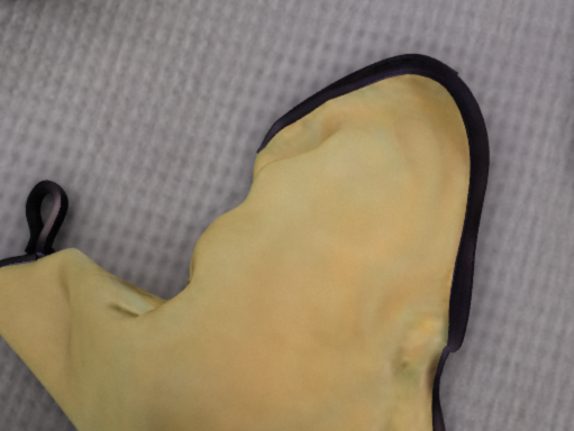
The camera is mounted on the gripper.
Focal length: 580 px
**How far does the camera sit from the yellow cloth seen at x=343, y=297?
1. 29.3 cm
2. 45.2 cm**
1

**What depth does the camera see point x=1, y=369 at?
1. 71.3 cm
2. 47.0 cm
3. 30.9 cm
4. 108.4 cm**
3

**distance the yellow cloth seen at x=343, y=297 and point x=20, y=392
1. 12.7 cm
2. 8.9 cm
3. 18.0 cm
4. 6.2 cm**
3

**Can you tell if point x=363, y=291 is more than 20 cm away from the camera?
1. No
2. Yes**
2

**Depth to point x=446, y=146, please.
1. 16.0 cm
2. 32.1 cm
3. 8.0 cm
4. 64.1 cm**
2

